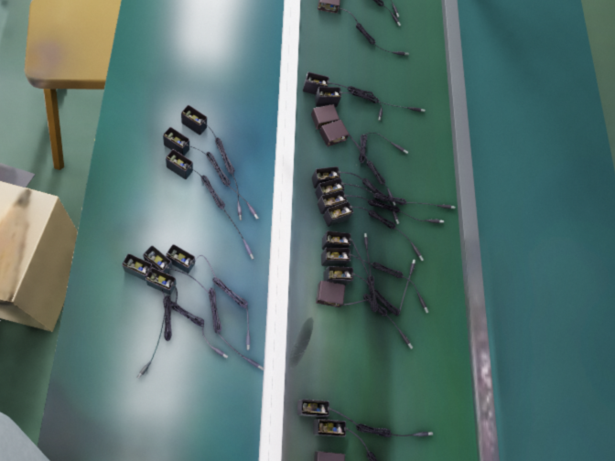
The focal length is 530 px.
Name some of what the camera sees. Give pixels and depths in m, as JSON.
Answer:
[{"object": "stool", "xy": [82, 32], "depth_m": 1.446}, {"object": "white rail", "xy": [277, 288], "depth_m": 1.005}, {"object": "adapter", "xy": [323, 207], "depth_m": 1.071}]

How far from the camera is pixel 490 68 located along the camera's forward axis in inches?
52.47

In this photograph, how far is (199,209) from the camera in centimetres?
104.7

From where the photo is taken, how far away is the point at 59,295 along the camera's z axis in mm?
1533

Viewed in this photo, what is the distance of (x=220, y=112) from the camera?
1.136 m

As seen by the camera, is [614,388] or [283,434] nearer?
[283,434]

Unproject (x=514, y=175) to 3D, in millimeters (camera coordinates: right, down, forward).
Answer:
(464, -124, 1232)

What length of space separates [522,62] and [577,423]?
0.845m

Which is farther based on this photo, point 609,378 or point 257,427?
point 609,378

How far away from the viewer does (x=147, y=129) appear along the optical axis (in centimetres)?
108.6

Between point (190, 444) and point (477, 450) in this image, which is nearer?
point (190, 444)

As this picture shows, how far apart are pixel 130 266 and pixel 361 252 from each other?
457mm

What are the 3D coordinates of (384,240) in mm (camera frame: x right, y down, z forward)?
(158, 21, 1107)

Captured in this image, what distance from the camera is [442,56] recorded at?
1.317 m

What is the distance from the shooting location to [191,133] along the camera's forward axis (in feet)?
3.623

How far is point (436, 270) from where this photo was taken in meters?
1.106

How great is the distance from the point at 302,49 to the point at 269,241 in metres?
0.484

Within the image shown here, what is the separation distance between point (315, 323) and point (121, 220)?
0.426 metres
